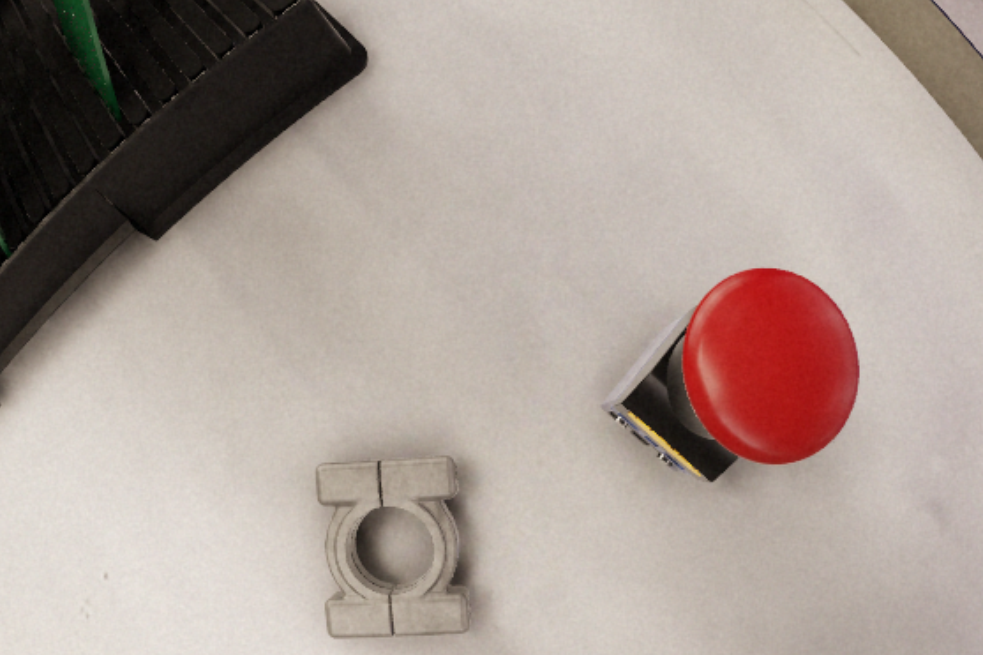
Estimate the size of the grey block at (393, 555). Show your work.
Actual span ≈ 4.8 cm
Opposite edges: (386, 459), (399, 637)
Span in the image = √((399 − 386)² + (637 − 459)²) = 178 px
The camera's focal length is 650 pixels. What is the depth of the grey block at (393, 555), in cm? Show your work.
Distance = focal length × actual span ÷ span in the image = 650 × 4.8 ÷ 178 = 17.5 cm
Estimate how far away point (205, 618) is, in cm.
18.0
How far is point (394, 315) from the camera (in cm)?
18.7
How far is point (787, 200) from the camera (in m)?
0.191
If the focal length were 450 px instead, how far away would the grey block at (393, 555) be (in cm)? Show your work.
Distance = focal length × actual span ÷ span in the image = 450 × 4.8 ÷ 178 = 12.1 cm
